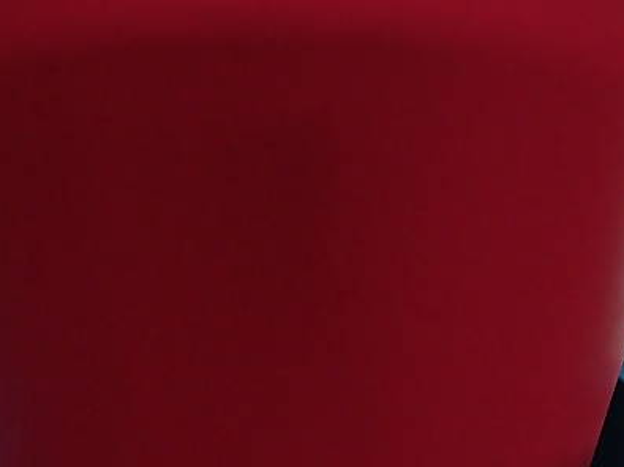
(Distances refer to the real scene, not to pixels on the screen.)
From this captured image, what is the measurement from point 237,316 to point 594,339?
28 mm

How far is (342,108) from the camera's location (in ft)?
0.10

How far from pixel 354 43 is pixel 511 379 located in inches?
0.98

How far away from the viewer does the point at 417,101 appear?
3.1cm

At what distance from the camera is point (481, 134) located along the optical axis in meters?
0.03

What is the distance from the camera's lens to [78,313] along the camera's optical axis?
0.121ft

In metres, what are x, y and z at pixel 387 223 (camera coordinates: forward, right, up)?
(0.034, 0.004, 0.000)

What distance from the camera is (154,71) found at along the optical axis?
30 mm

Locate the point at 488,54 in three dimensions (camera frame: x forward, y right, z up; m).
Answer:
(0.032, 0.009, 0.009)

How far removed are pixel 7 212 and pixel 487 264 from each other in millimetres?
29

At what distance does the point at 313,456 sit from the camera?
0.128 ft

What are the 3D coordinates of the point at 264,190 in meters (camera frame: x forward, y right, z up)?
(0.032, -0.003, 0.002)

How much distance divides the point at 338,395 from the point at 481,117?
0.02 meters

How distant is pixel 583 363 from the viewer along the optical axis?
0.150ft

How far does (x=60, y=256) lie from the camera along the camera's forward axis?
0.117ft

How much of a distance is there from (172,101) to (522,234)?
0.84 inches

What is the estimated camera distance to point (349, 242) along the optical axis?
3.4cm
